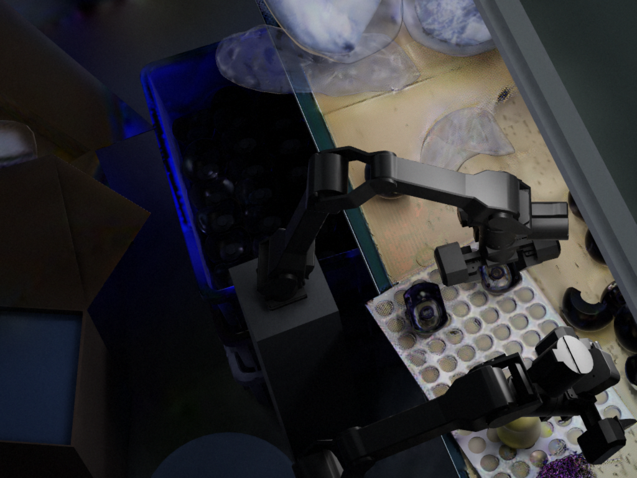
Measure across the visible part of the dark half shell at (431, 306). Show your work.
Real size ≈ 6.0 cm
Edges: (408, 313), (444, 303)
Size in the image = √((444 - 408)² + (313 - 303)²) = 37 px
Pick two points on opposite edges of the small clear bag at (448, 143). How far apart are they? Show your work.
Real size ≈ 13.9 cm
Edges: (421, 152), (500, 127)
Size in the image = √((500 - 421)² + (152 - 127)²) = 83 px
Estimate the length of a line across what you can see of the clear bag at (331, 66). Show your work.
Real size ≈ 35.1 cm
Edges: (215, 52), (419, 77)
Size in the image = √((419 - 215)² + (77 - 52)²) = 206 px
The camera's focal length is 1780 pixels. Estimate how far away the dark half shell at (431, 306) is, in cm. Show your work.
Distance = focal length × real size / size in the image = 1780 × 6.0 / 37 = 288.6 cm
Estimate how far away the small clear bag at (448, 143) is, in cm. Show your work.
Distance = focal length × real size / size in the image = 1780 × 13.9 / 83 = 298.1 cm
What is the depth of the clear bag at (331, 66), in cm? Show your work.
Distance = focal length × real size / size in the image = 1780 × 35.1 / 206 = 303.3 cm
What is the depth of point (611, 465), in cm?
268.4
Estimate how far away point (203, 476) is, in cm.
306.1
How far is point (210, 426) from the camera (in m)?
3.56
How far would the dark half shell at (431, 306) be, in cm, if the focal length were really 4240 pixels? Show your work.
Distance = focal length × real size / size in the image = 4240 × 6.0 / 37 = 687.6 cm
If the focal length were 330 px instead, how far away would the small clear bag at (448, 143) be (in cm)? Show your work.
Distance = focal length × real size / size in the image = 330 × 13.9 / 83 = 55.3 cm
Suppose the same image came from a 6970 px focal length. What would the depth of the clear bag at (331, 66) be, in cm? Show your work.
Distance = focal length × real size / size in the image = 6970 × 35.1 / 206 = 1187.6 cm
